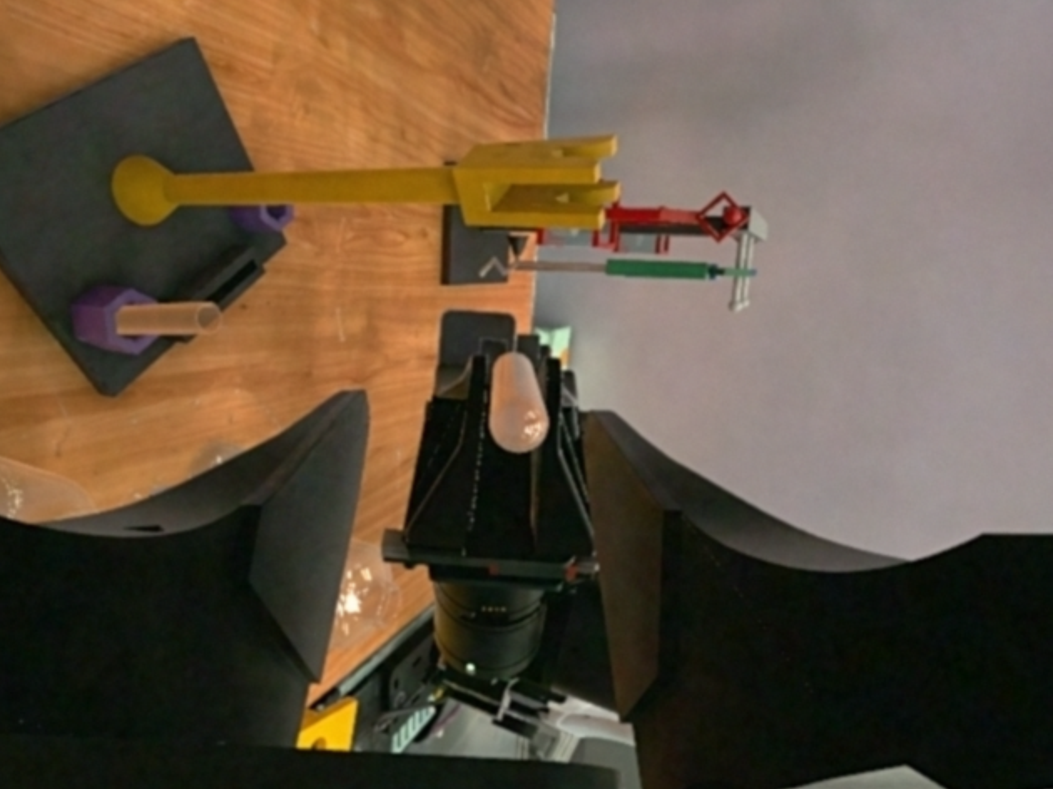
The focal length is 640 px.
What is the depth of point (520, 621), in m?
0.295
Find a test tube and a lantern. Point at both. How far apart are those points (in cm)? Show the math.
Test tube: pixel (523, 433), depth: about 13.1 cm
Lantern: pixel (624, 216), depth: about 44.4 cm
Difference in the image plane: about 16.0 cm
Depth difference = 44.4 - 13.1 = 31.3 cm
Straight-line distance = sqrt(difference in the image plane^2 + depth difference^2) = sqrt(16.0^2 + 31.3^2) = 35.2 cm
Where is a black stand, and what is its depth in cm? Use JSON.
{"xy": [97, 154], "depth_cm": 28.8}
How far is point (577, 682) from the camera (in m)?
0.291
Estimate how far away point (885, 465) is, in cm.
72.8
